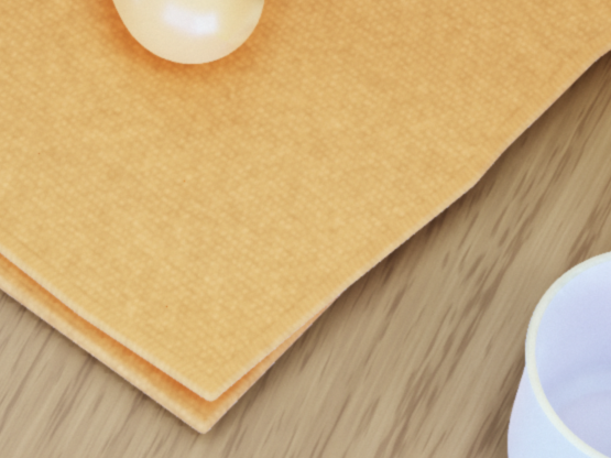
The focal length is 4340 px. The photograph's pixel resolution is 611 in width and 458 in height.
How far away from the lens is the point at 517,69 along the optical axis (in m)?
0.933

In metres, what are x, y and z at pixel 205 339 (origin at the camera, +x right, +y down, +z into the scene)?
(-0.021, 0.023, 0.888)

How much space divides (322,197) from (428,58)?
0.143ft

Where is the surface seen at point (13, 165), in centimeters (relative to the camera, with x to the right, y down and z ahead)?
(-6.1, -1.3, 90.6)

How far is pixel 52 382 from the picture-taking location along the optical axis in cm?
88.8

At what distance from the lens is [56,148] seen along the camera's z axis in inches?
35.80

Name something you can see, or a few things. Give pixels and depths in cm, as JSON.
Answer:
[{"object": "orange cloth", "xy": [371, 56], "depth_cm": 93.1}]

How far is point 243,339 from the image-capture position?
2.916 ft

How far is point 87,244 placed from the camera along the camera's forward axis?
0.898m

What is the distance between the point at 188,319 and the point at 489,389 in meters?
0.064

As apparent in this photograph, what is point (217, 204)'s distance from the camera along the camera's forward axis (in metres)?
0.906

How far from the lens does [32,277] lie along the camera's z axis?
35.19 inches

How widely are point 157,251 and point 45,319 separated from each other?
2.7 cm

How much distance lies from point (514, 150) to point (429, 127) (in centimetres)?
2.1

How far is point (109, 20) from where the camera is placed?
3.045ft
